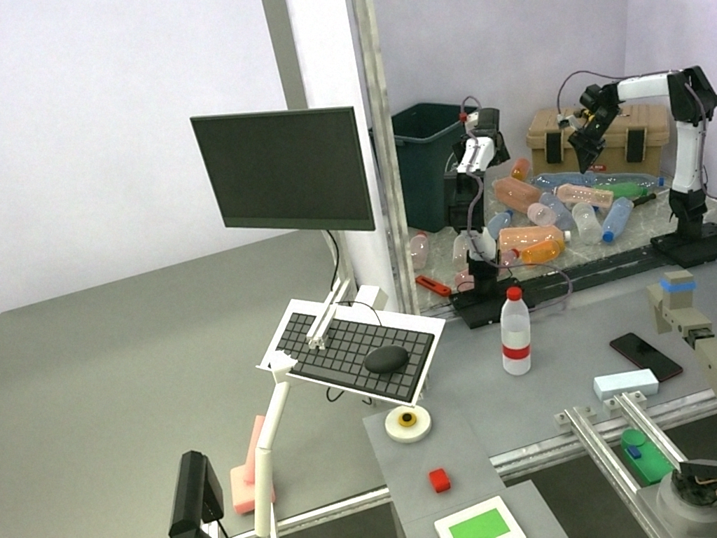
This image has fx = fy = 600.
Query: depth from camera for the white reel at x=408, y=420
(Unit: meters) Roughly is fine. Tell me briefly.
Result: The depth is 1.3 meters.
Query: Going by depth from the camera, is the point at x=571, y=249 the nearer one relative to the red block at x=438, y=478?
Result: No.
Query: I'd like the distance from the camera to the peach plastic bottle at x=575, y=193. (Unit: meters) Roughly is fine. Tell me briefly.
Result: Roughly 1.9 meters.
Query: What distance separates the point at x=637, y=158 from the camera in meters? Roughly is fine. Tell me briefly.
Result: Maybe 2.0 meters.
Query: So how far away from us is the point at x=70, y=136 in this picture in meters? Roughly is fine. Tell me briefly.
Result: I'd say 1.9 meters.
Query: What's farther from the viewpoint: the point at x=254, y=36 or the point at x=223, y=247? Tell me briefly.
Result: The point at x=223, y=247 sits farther back.
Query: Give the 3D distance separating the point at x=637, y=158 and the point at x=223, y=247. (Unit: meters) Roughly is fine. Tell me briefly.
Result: Close to 1.5 meters.
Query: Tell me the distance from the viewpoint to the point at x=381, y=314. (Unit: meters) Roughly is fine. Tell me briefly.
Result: It's about 1.1 meters away.
